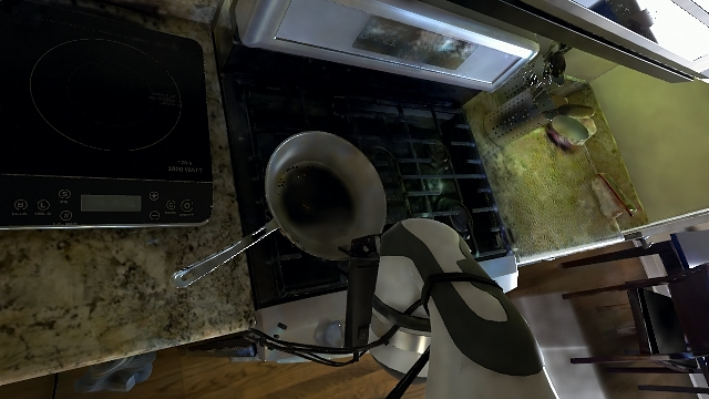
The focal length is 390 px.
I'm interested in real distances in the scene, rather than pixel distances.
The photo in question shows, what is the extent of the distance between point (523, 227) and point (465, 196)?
0.750 feet

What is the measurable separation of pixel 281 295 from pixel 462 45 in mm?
684

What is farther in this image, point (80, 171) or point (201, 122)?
point (201, 122)

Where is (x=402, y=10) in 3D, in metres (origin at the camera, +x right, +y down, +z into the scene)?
(0.093, -0.366, 0.754)

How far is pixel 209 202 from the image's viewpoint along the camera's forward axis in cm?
65.4

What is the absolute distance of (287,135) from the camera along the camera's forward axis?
866 millimetres

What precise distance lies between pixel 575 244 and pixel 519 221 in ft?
0.968

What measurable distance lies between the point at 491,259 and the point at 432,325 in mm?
813

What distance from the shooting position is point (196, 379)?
1.390 m

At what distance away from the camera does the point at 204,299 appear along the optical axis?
64.8 centimetres

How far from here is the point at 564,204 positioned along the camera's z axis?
138.9 cm

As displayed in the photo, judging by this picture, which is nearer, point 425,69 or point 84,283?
point 84,283

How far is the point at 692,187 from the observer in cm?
137.5

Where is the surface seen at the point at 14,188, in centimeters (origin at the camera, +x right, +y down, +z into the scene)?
(-45.0, -1.4, 51.6)

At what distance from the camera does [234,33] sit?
0.734 metres

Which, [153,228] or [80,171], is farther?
[153,228]

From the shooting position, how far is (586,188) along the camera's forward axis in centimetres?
152.2
